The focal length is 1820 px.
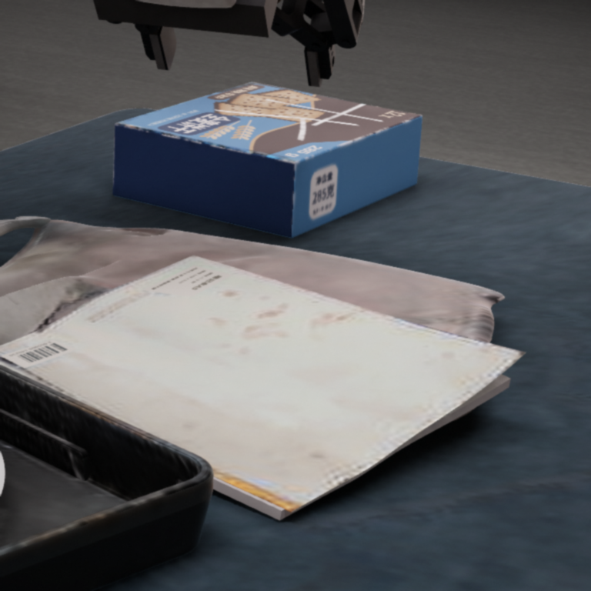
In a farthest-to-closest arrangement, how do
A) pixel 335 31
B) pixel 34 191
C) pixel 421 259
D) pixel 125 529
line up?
1. pixel 34 191
2. pixel 421 259
3. pixel 335 31
4. pixel 125 529

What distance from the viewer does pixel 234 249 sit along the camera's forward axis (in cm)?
101.8

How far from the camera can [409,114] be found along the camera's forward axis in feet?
4.113

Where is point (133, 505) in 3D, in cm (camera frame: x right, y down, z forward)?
(-6.2, 8.1, 69.5)

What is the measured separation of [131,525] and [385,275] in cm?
33.5

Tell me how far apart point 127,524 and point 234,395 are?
0.532ft

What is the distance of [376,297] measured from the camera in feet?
3.149

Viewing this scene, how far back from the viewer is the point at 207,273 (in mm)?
953

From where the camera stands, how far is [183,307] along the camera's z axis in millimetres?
920

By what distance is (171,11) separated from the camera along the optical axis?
3.018 feet

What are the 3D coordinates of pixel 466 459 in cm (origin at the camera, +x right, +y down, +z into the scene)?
(7.9, 7.5, 83.4)

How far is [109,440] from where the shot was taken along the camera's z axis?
77.3 centimetres

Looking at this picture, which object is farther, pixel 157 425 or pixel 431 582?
pixel 157 425

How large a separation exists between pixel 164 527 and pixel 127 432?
6.5 cm

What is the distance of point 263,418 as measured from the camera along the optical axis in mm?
828

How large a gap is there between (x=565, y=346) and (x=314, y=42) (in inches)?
8.81

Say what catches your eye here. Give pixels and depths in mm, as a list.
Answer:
- blue snack box [296, 154]: 1138 mm

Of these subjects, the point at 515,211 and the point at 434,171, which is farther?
the point at 434,171
